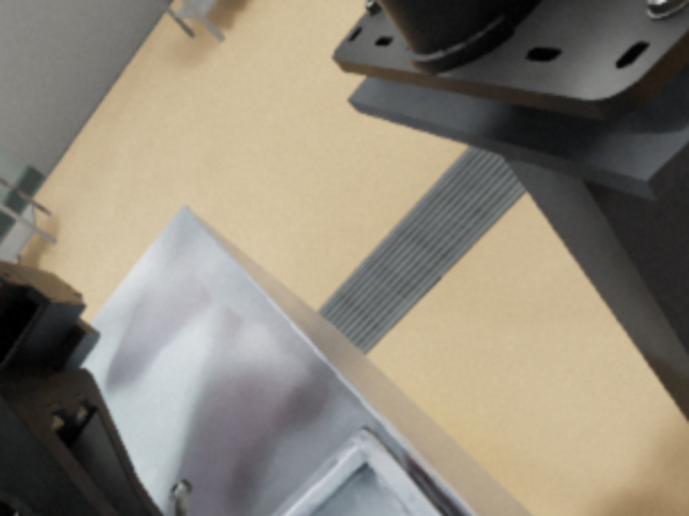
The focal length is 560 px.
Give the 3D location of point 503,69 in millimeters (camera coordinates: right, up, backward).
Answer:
(53, 71, -267)

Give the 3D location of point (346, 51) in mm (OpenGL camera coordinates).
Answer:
(-10, 118, -367)

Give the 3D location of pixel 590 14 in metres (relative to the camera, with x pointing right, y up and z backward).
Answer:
(0.078, 0.084, -0.255)

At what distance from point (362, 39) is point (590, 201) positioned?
152 millimetres

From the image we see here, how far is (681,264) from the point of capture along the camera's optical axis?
40.4 centimetres

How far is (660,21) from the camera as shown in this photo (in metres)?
0.23

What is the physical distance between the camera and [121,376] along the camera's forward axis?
400 mm

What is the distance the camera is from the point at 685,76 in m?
0.26

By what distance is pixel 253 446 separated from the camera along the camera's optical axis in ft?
0.91

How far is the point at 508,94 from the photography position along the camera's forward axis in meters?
0.26

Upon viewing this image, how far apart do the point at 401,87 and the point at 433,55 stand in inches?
3.23

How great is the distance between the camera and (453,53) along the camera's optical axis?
28.1cm

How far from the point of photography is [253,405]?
0.29 m

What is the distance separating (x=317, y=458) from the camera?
9.88 inches
